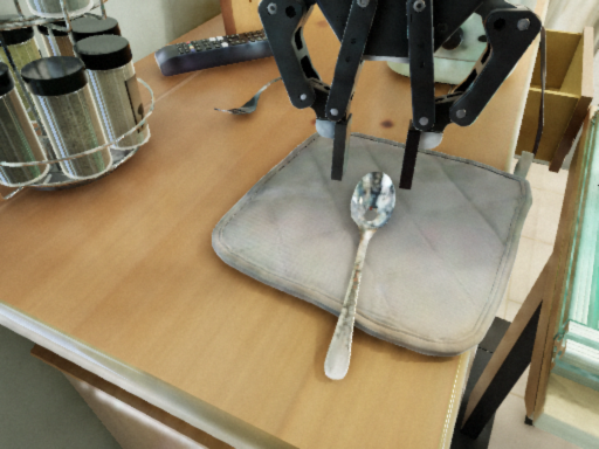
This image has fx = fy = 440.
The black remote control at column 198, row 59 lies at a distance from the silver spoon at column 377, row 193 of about 34 cm.
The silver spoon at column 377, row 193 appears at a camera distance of 36 cm.
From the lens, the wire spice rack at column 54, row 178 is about 41 cm away.
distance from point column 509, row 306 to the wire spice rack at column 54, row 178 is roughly 134 cm
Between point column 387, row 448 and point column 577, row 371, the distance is 25 cm.
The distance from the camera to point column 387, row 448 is 23 cm.
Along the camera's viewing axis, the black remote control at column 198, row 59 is 57 cm out.
